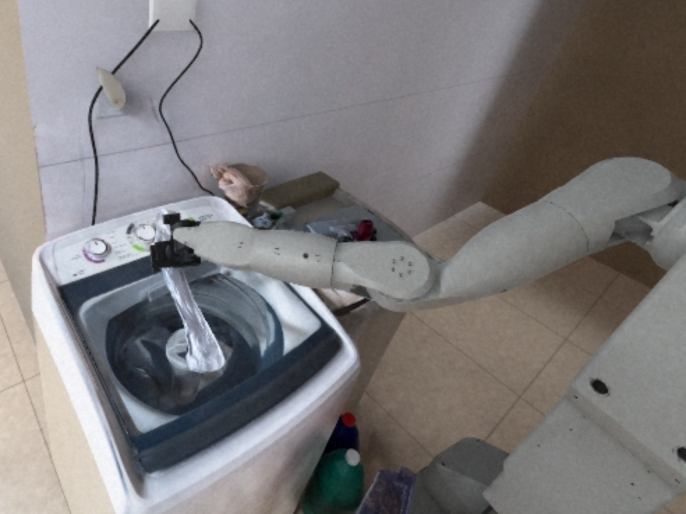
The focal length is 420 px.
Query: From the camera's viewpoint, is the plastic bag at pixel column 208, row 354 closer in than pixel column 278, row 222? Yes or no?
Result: yes
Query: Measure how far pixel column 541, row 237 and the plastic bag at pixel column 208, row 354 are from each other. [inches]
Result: 26.0 in
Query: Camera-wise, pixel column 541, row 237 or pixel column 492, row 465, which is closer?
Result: pixel column 541, row 237
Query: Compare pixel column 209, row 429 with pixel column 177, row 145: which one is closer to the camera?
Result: pixel column 209, row 429
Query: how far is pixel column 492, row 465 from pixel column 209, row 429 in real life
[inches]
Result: 41.6 in
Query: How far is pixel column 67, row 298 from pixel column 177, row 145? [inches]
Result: 21.2 in
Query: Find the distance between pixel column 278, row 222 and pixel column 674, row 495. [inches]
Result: 39.5 in
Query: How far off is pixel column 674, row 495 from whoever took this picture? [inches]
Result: 38.3 in
